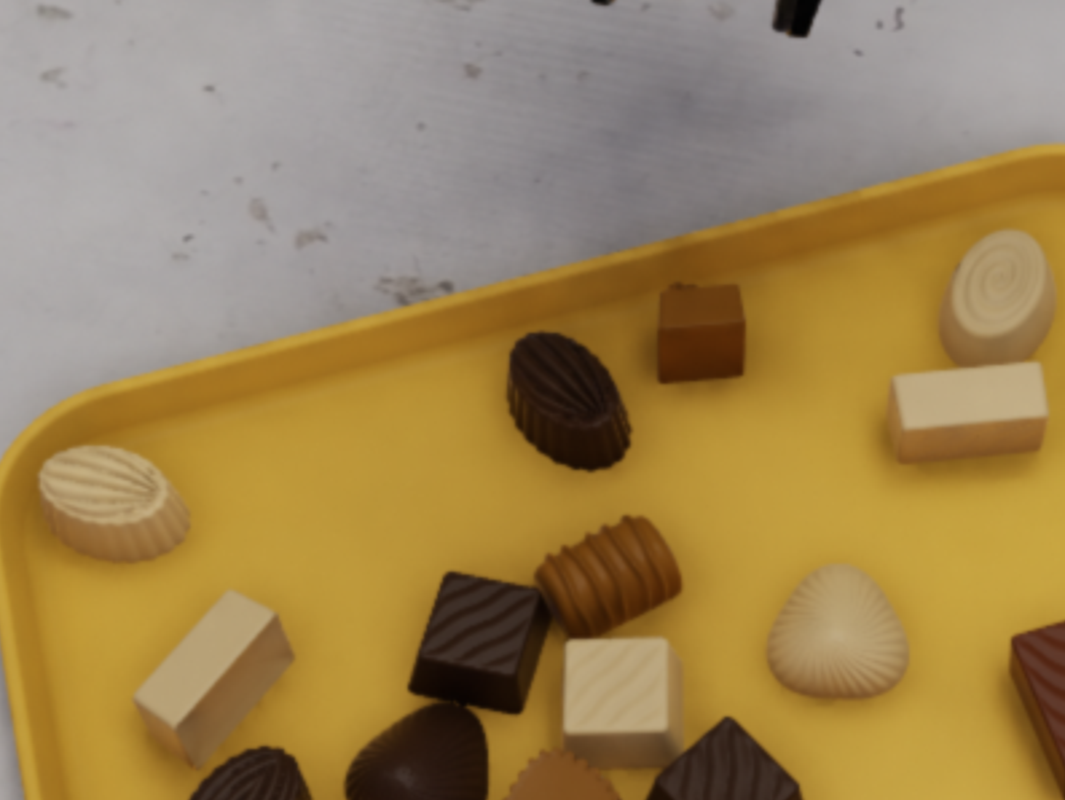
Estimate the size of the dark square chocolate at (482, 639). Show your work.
Actual size ≈ 2.9 cm
Edge pixels: (464, 705), (500, 580)
Size in the image = √((500 − 464)² + (705 − 580)²) = 130 px
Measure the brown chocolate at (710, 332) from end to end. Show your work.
Actual size ≈ 2.1 cm
Edge pixels: (657, 332), (745, 332)
Size in the image = 745 − 657 = 88 px
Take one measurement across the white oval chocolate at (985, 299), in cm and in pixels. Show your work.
Actual size ≈ 2.9 cm
Edge pixels: (941, 299), (1056, 299)
Size in the image = 1056 − 941 = 115 px
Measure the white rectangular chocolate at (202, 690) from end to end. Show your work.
Actual size ≈ 3.9 cm
Edge pixels: (158, 740), (273, 612)
Size in the image = √((273 − 158)² + (740 − 612)²) = 172 px
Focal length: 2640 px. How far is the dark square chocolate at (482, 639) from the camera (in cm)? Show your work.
Depth = focal length × actual size / size in the image = 2640 × 2.9 / 130 = 58.9 cm
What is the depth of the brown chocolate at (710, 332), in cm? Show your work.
Depth = focal length × actual size / size in the image = 2640 × 2.1 / 88 = 63.0 cm
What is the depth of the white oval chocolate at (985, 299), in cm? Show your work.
Depth = focal length × actual size / size in the image = 2640 × 2.9 / 115 = 66.6 cm
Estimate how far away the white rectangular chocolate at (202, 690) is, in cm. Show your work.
Depth = focal length × actual size / size in the image = 2640 × 3.9 / 172 = 59.9 cm
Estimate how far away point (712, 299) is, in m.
0.638
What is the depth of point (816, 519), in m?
0.625
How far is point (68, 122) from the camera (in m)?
0.725
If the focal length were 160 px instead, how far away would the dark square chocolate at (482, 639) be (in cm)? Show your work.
Depth = focal length × actual size / size in the image = 160 × 2.9 / 130 = 3.6 cm
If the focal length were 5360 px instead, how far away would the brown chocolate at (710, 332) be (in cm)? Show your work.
Depth = focal length × actual size / size in the image = 5360 × 2.1 / 88 = 127.9 cm
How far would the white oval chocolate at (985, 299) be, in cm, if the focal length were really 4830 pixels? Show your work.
Depth = focal length × actual size / size in the image = 4830 × 2.9 / 115 = 121.8 cm
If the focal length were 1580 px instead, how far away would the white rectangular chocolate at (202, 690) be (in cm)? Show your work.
Depth = focal length × actual size / size in the image = 1580 × 3.9 / 172 = 35.8 cm
